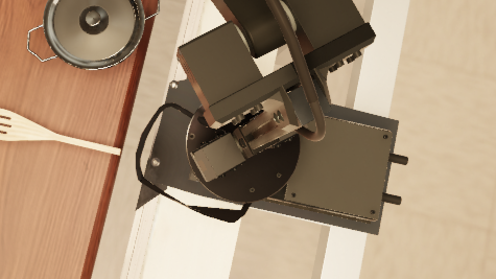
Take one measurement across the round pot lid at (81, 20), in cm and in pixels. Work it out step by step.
Real span ≈ 9.9 cm
Edges: (43, 20), (145, 20)
Apparent span = 145 - 43 = 102 px
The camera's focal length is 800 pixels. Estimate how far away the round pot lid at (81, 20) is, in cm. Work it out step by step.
Distance from the camera = focal length · real span / apparent span = 800 · 9.9 / 102 = 77.6 cm
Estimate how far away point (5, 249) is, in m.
0.775
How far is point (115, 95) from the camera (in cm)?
81.1
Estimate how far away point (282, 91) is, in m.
0.441
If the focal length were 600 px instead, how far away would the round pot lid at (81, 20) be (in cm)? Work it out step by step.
Distance from the camera = focal length · real span / apparent span = 600 · 9.9 / 102 = 58.2 cm
